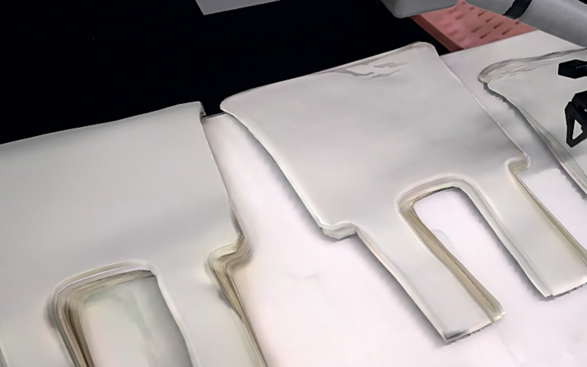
<question>Quick one: the spot at pixel (514, 149) nearer the lens than the spot at pixel (206, 50)? Answer yes or no.</question>
<answer>Yes</answer>
<question>Determine the distance from the spot at pixel (514, 149) to the spot at pixel (44, 110).</question>
<answer>About 171.9 cm</answer>
<question>Which sits further from the lens, the spot at pixel (44, 110) or the spot at pixel (466, 116)?</question>
<answer>The spot at pixel (44, 110)</answer>
<question>Tell me the distance from the viewpoint to the spot at pixel (59, 187).</question>
<answer>About 94.6 cm</answer>
<question>What distance separates the spot at pixel (579, 160) from the camera?</question>
<answer>About 109.8 cm</answer>
<question>depth from camera for the spot at pixel (197, 145)</question>
<answer>About 103.2 cm</answer>
